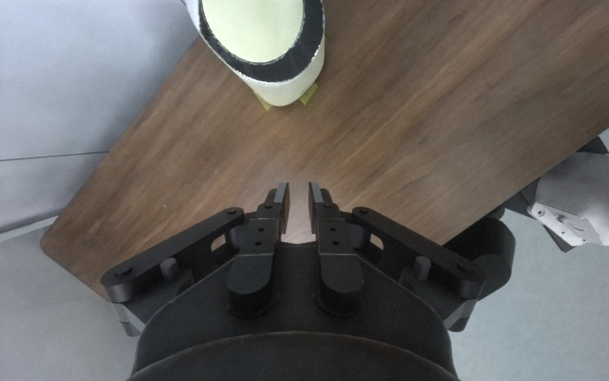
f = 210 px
Comparing how far the point at <133, 57> and the cream colored bin at <296, 71> are from the camera, the nearer is the cream colored bin at <296, 71>.
Comparing how far the point at <455, 24> and the point at <522, 276> are from the camera, the nearer is the point at <455, 24>.
Comparing how far the point at <581, 257> and the point at <384, 284> are from the camera, the nearer is the point at <384, 284>.
The distance from the camera to the point at <539, 5> comes out to 32.1cm.
